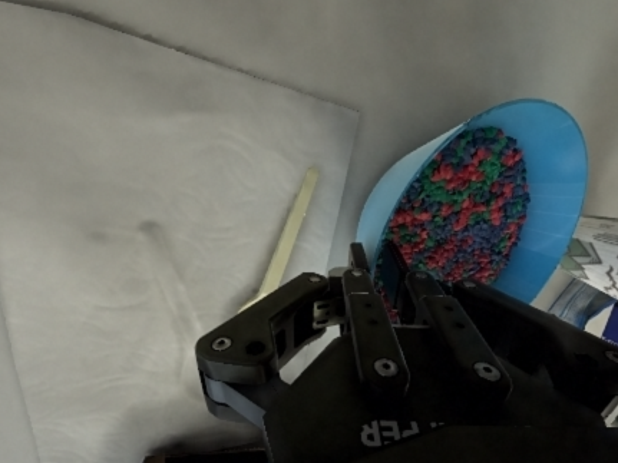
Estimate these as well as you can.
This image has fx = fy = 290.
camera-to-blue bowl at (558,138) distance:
181 mm.
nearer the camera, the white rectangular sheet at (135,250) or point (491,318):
Point (491,318).
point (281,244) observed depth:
191 mm.
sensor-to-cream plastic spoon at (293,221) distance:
191 mm.
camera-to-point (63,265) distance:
157 mm.
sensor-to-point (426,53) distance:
199 mm.
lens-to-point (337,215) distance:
208 mm.
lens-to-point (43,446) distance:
179 mm.
